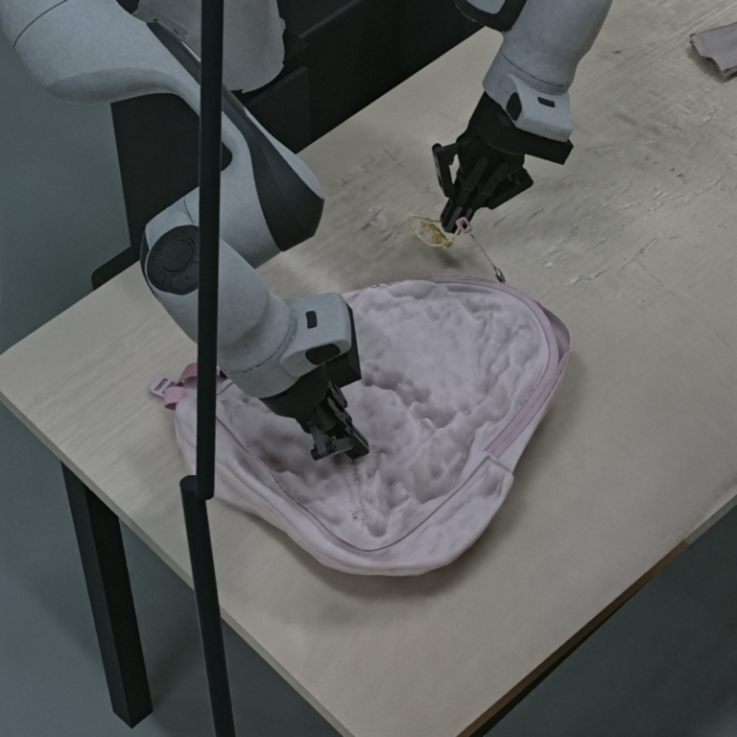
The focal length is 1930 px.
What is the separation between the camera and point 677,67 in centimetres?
248.5

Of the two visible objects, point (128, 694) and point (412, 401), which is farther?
point (128, 694)

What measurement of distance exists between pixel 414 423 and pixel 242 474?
19.9cm

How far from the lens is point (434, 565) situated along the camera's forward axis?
1.923m

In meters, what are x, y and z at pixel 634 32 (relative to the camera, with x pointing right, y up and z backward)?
(0.349, 0.440, -2.532)

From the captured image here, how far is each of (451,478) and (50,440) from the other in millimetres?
440

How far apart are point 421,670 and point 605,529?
0.844 feet

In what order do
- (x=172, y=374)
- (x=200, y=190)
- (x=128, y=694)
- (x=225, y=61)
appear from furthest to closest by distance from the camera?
(x=128, y=694) > (x=225, y=61) > (x=172, y=374) > (x=200, y=190)

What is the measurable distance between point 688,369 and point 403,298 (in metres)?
0.327

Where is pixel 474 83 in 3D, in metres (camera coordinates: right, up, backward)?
(0.135, 0.363, -2.468)

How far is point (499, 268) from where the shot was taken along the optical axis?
225.5cm

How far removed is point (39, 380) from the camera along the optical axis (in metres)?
2.149

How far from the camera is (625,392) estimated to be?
2.130 meters

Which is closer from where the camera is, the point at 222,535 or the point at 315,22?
the point at 222,535

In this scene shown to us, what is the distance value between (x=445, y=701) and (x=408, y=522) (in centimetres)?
18.9

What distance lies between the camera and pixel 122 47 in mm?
1840

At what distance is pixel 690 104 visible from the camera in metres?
2.439

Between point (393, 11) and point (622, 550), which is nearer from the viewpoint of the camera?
point (622, 550)

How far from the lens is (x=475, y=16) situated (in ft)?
6.876

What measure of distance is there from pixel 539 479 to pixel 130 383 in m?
0.466

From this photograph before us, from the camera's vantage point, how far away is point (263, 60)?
2.426m

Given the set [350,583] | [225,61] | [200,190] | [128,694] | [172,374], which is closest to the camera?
[200,190]

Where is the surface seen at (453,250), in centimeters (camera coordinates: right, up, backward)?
(10.0, 13.8, -227.4)
